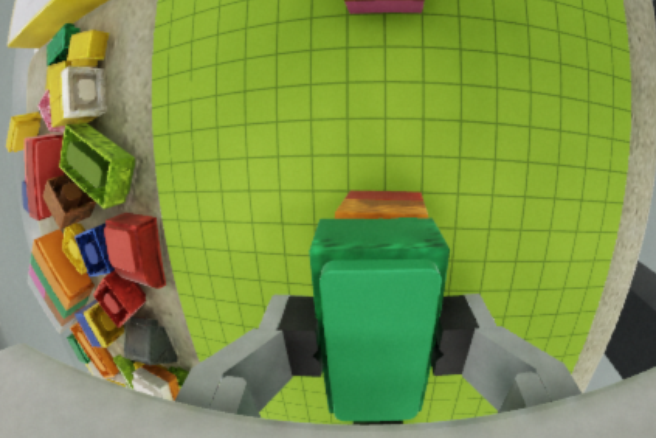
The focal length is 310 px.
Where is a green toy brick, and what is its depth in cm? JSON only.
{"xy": [391, 283], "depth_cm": 6.6}
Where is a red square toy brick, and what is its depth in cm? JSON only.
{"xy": [113, 300], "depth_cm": 16.2}
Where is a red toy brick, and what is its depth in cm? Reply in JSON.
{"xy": [121, 233], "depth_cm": 14.4}
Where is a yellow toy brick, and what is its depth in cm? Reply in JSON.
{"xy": [25, 128], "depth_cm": 13.9}
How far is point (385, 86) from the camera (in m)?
0.123
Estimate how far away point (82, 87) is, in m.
0.125
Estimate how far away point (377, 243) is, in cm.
7.1
